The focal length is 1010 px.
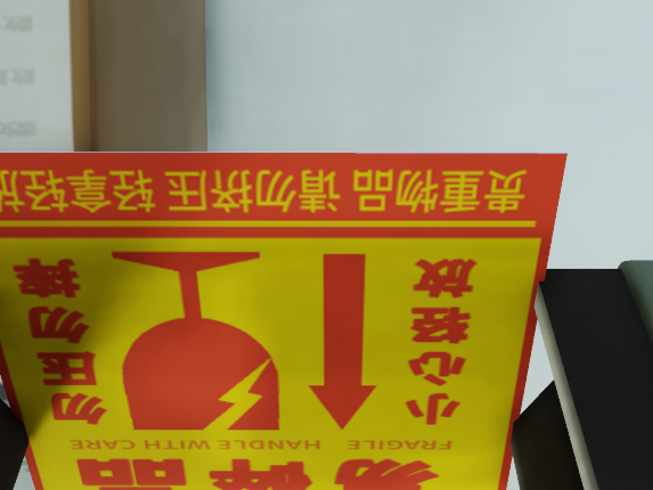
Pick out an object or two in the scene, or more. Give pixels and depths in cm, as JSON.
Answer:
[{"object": "yellow warning sticker", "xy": [378, 390], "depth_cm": 9.4}]

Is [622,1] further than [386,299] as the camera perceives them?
Yes

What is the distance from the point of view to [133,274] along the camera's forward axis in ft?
0.280

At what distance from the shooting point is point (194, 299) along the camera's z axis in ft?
0.286

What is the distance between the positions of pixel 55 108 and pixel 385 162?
0.063 meters

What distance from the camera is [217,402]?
0.096m

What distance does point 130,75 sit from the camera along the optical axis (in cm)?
13.9

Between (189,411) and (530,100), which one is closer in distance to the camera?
(189,411)

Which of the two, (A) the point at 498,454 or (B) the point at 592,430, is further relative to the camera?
(A) the point at 498,454

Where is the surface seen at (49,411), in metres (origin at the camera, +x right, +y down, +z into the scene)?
(-0.027, 0.016, 0.097)

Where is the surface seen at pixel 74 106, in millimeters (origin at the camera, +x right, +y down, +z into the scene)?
(-32, -17, 126)

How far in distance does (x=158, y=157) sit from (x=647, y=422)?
41mm

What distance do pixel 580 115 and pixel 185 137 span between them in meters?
0.070

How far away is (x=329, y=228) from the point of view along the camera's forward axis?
82 mm

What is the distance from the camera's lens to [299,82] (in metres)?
0.184

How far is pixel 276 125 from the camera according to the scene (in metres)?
0.185

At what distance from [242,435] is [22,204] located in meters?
0.033

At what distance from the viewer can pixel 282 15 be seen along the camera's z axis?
183mm
